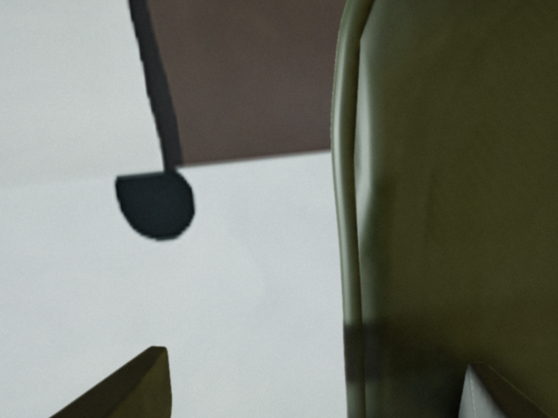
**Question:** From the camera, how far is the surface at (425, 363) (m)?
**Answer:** approximately 0.113 m

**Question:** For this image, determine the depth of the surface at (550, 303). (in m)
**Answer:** approximately 0.115 m

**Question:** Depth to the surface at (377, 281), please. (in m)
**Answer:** approximately 0.109 m

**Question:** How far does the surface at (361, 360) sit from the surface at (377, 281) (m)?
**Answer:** approximately 0.014 m

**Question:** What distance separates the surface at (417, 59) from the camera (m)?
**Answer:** approximately 0.102 m

